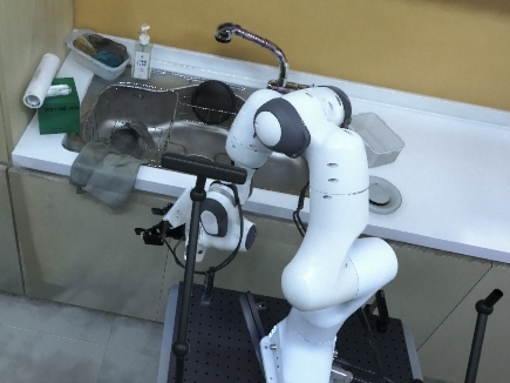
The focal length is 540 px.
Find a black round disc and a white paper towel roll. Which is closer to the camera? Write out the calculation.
Black round disc: at (211, 89), depth ≈ 192.7 cm
White paper towel roll: at (36, 92), depth ≈ 151.2 cm
Comparison: 151.2 < 192.7
Closer to the camera: white paper towel roll
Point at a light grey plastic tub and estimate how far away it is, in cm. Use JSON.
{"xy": [97, 66], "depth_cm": 186.6}
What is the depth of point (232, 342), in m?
1.36
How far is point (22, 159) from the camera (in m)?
1.58
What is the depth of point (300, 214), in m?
1.56
